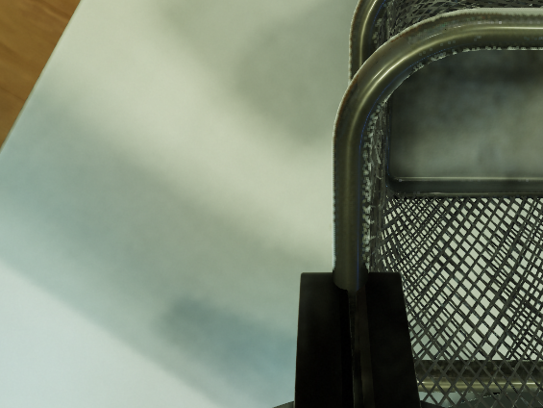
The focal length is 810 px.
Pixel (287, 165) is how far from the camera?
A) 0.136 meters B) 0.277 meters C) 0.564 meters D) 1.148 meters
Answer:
B)
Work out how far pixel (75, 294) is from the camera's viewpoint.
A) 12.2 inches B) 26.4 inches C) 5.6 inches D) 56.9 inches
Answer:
A)
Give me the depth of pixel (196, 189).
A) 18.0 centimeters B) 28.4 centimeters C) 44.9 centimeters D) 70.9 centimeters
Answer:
B)
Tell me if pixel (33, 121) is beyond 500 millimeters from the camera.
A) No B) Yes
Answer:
A)
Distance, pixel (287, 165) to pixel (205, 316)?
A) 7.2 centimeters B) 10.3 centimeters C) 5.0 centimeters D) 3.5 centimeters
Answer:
A)
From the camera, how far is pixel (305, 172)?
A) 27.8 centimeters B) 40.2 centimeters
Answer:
A)
